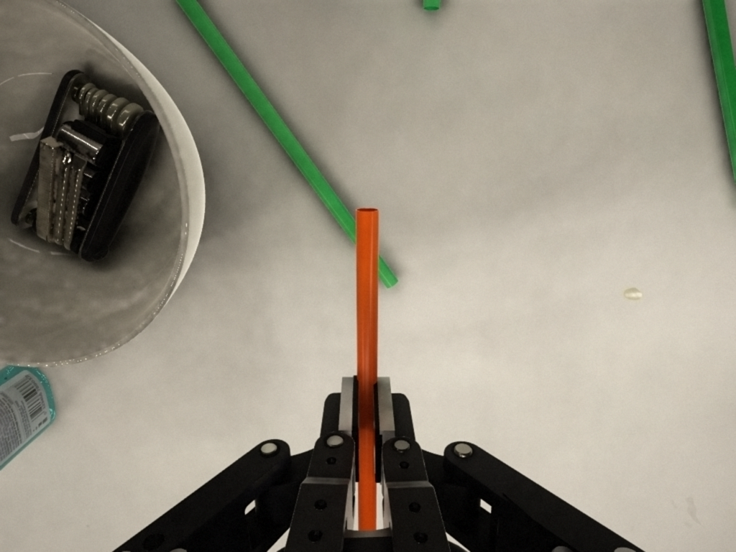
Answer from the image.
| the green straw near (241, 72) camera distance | 9.2 inches |
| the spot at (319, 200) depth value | 10.2 inches |
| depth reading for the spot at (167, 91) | 9.6 inches |
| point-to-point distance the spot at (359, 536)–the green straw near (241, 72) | 8.4 inches |
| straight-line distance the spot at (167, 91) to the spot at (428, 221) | 6.1 inches |
